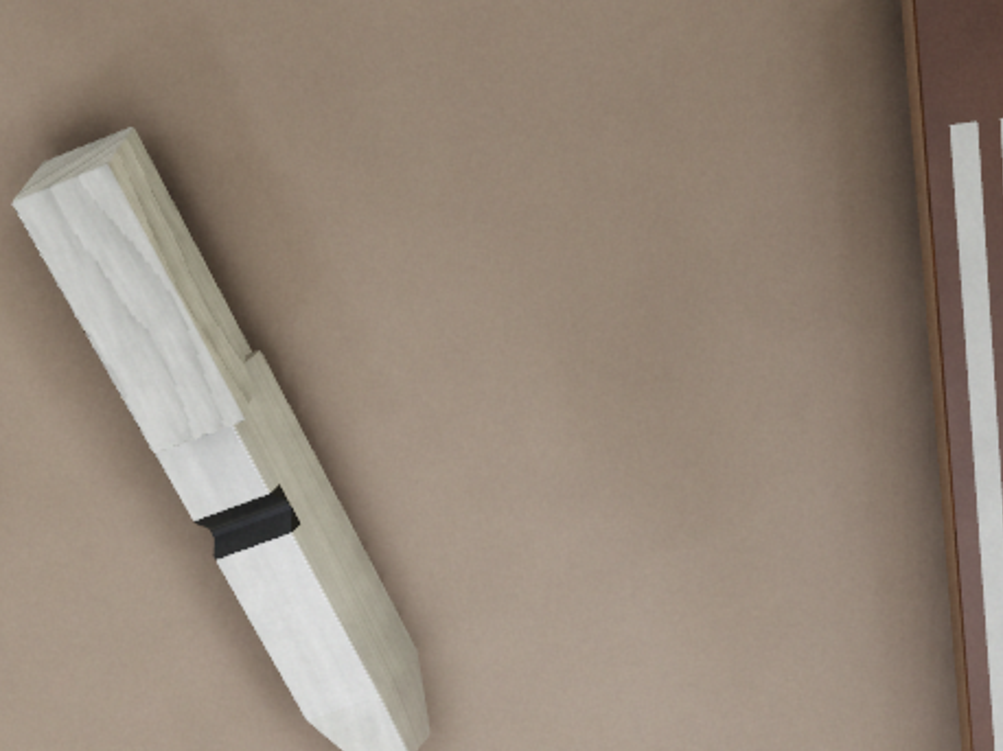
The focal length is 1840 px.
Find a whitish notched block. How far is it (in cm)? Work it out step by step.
Location: (231, 406)
Opposite edges: (175, 489), (296, 420)
Apparent size = sqrt((296 - 175)^2 + (489 - 420)^2) = 139 px
Actual size ≈ 1.7 cm
Distance from the camera = focal length * actual size / apparent size = 1840 * 1.7 / 139 = 22.5 cm
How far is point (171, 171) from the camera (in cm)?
21.7
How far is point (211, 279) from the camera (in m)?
0.22
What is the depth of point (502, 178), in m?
0.22
